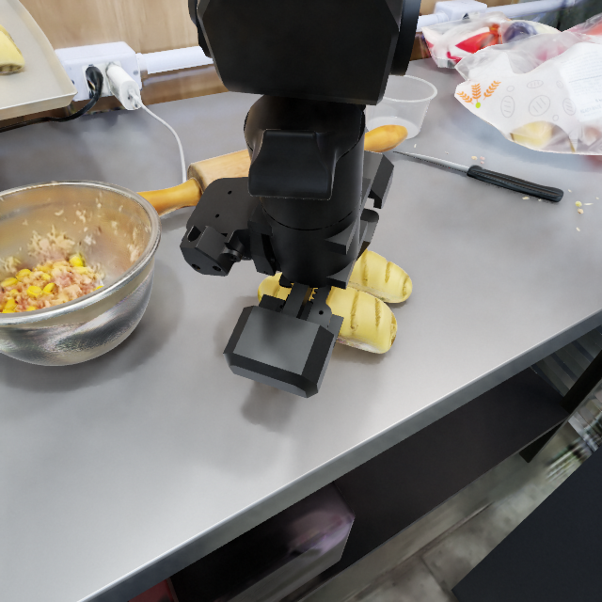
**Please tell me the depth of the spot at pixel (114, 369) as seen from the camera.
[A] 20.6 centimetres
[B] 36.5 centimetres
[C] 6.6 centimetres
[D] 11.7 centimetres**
[B] 36.5 centimetres

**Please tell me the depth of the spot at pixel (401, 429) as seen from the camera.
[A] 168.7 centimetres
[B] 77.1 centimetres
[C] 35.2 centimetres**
[C] 35.2 centimetres

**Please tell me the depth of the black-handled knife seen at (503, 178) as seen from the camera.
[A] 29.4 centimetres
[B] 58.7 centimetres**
[B] 58.7 centimetres

